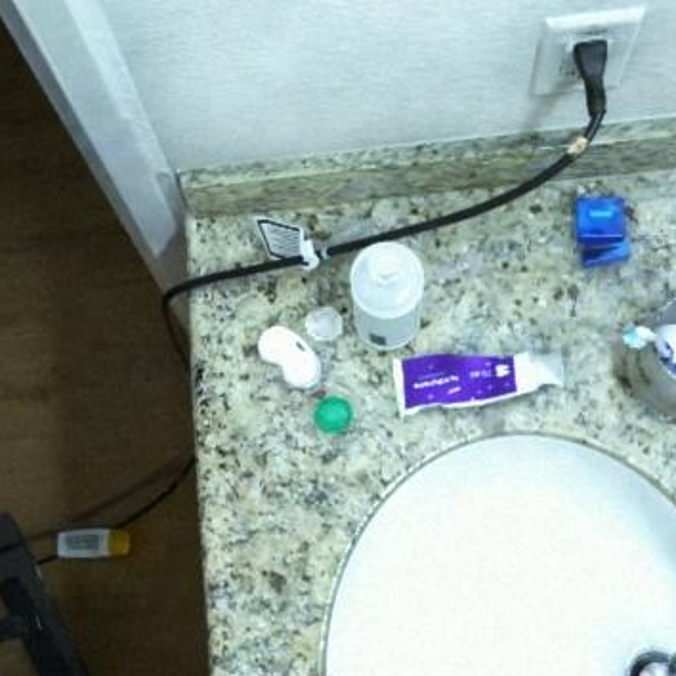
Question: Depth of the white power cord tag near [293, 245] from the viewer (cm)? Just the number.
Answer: 108.8

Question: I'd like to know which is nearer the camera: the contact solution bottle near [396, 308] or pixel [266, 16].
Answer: pixel [266, 16]

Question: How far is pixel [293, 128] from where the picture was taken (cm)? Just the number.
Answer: 104.8

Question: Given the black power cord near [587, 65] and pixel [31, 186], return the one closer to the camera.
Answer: black power cord near [587, 65]

